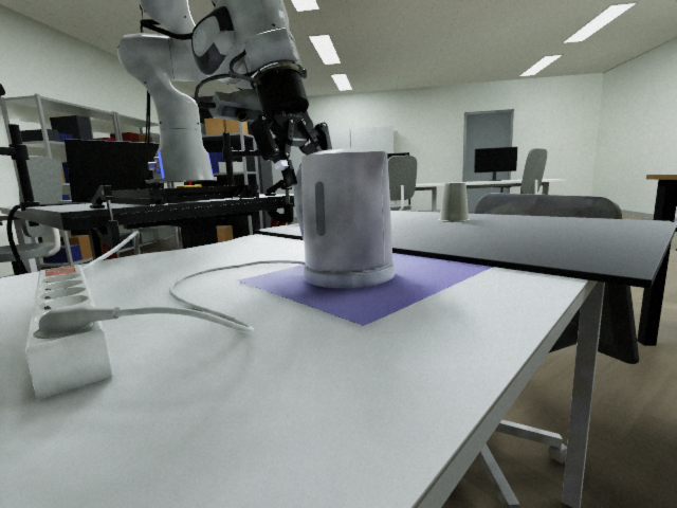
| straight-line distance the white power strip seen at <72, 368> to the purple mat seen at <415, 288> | 367 millimetres |
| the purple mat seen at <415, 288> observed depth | 478 millimetres |
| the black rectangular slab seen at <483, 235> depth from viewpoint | 784 millimetres |
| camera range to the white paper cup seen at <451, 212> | 1016 millimetres |
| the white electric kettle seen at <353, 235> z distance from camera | 475 millimetres |
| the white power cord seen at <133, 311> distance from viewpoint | 277 millimetres |
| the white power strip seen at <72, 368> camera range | 272 millimetres |
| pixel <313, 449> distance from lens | 203 millimetres |
